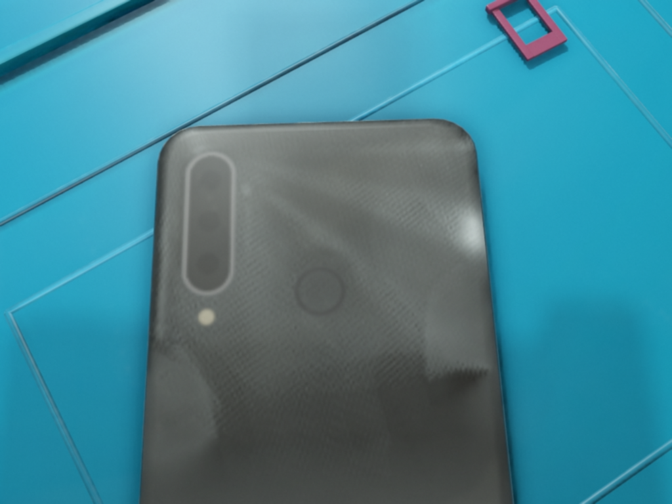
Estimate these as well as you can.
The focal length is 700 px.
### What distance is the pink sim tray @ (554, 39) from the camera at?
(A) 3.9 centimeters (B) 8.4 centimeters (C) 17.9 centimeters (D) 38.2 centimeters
C

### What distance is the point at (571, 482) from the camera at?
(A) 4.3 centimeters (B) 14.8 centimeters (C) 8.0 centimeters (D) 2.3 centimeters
B

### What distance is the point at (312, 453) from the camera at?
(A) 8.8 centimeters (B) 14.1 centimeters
B

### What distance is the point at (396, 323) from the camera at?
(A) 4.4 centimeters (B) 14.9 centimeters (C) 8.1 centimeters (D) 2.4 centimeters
B

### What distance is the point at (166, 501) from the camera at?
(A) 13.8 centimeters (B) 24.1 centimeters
A

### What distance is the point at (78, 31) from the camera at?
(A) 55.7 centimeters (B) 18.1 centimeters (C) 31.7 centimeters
B

